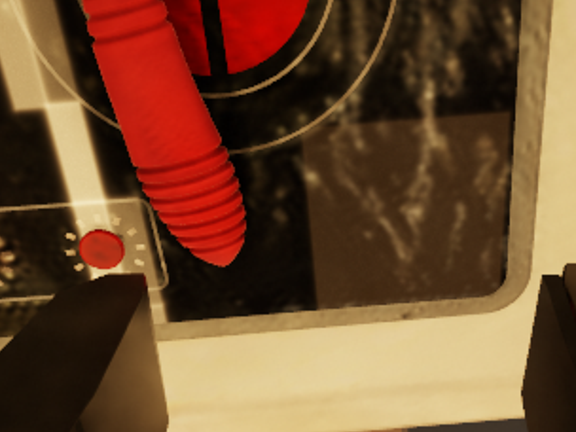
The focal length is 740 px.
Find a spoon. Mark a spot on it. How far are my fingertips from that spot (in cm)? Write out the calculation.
Where the fingertips would meet: pixel (337, 322), depth ≈ 11.0 cm
Spoon: pixel (137, 67), depth ≈ 16.3 cm
Ahead = object depth - fingertip depth = 16.3 - 11.0 = 5.3 cm
Right of the fingertips ≈ -4.4 cm
Down from the fingertips ≈ -5.3 cm
Total distance = √(ahead² + right² + down²) = √(5.3² + (-4.4)² + (-5.3)²) = 8.7 cm
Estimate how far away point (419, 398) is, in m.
0.245
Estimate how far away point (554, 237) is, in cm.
21.6
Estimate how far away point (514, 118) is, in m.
0.192
